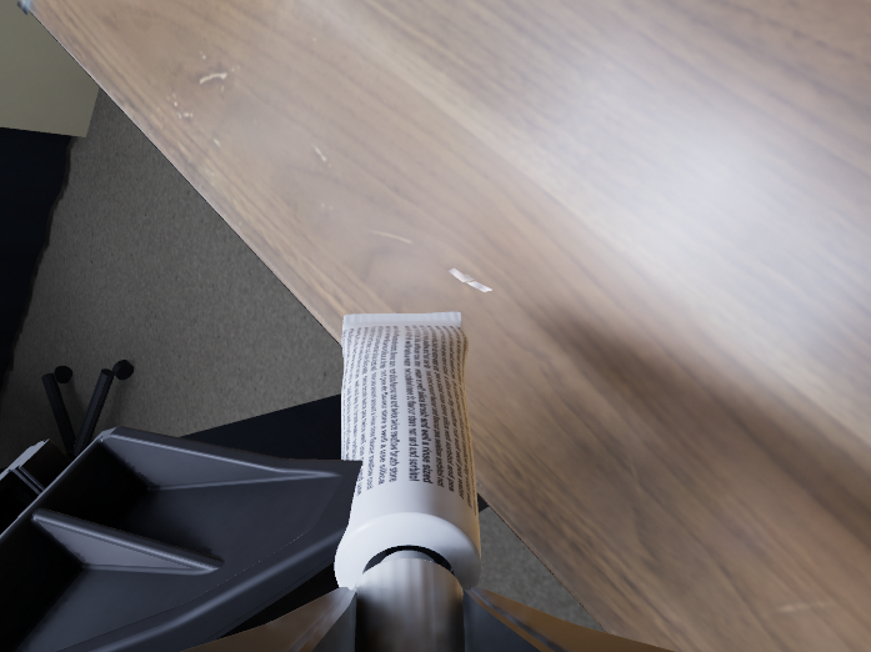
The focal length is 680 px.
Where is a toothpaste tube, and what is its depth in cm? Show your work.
Pixel: (420, 410)
Opposite edges: (341, 453), (473, 453)
Span in the image = 473 − 341 = 132 px
Actual span ≈ 2.5 cm
Depth = focal length × actual span / span in the image = 680 × 2.5 / 132 = 12.9 cm
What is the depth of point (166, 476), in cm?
15.1
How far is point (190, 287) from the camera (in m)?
1.788
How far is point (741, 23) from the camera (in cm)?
19.6
